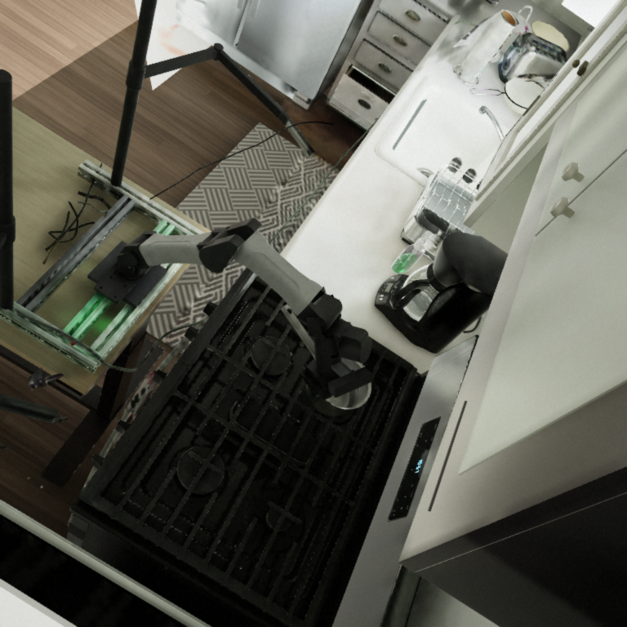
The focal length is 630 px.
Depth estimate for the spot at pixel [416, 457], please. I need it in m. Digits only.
1.38
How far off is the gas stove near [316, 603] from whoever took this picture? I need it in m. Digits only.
1.31
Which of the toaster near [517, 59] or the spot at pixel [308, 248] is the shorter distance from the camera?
spot at pixel [308, 248]
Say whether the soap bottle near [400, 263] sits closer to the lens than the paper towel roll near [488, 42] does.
yes
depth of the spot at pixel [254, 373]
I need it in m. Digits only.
1.53
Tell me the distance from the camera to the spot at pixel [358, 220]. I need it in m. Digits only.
1.99
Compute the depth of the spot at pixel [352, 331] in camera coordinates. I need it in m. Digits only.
1.30
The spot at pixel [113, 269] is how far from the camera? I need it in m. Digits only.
1.56
